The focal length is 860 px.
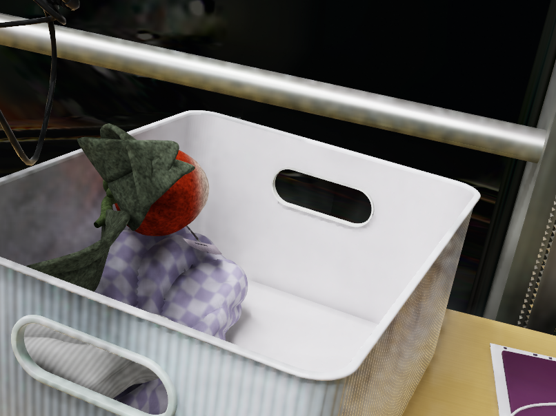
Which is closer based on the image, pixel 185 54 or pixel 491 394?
pixel 491 394

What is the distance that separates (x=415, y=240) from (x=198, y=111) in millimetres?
242

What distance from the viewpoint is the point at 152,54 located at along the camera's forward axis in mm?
953

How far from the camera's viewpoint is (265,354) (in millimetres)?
737

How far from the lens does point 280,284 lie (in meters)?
0.857

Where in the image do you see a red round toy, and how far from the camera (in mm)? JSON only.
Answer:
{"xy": [148, 205], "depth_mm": 608}

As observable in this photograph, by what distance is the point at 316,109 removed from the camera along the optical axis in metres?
0.927

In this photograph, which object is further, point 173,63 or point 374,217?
point 173,63

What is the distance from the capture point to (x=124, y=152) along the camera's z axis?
2.007 feet

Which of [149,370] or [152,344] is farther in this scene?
[149,370]

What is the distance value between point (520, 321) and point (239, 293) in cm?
35.1

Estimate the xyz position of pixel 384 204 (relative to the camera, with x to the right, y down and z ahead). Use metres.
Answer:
(0.098, -0.003, 0.791)

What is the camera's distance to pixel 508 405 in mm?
723

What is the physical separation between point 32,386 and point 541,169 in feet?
1.837

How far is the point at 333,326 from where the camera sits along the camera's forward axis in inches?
31.62

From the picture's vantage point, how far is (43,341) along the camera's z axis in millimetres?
543

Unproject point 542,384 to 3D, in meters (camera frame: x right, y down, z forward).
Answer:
(0.234, 0.156, 0.758)

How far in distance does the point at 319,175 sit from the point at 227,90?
7.58 inches
